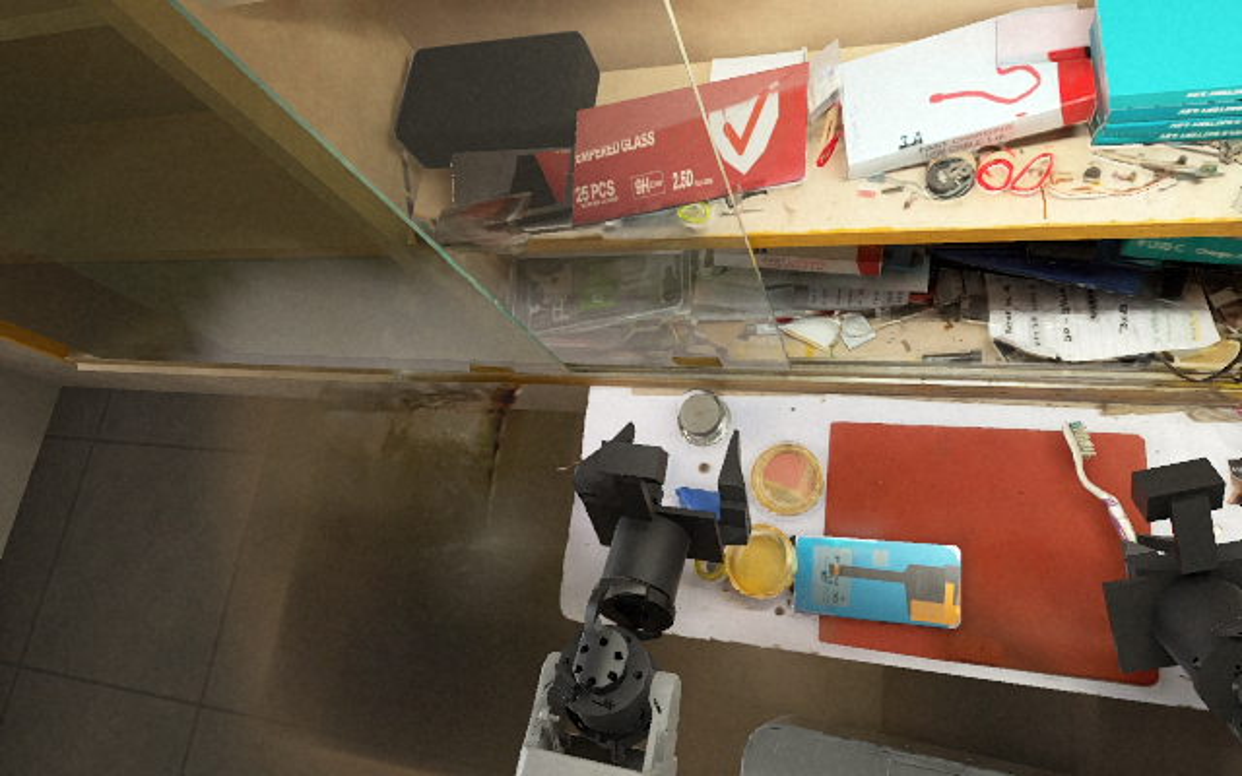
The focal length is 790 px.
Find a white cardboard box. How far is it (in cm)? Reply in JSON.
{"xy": [961, 111], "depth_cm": 51.5}
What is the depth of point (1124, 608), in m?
0.514
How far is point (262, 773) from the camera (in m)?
1.562
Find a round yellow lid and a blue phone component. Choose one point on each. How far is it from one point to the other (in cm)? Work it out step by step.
Round yellow lid: at (790, 470), depth ≈ 73.6 cm
Blue phone component: at (909, 590), depth ≈ 66.7 cm
Offset in the image plane ≈ 12.6 cm
Depth offset = 73.6 - 66.7 = 6.9 cm
Straight-line distance = √(offset in the image plane² + depth offset²) = √(12.6² + 6.9²) = 14.4 cm
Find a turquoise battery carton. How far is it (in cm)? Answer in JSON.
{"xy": [1143, 127], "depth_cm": 46.8}
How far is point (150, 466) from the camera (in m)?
1.899
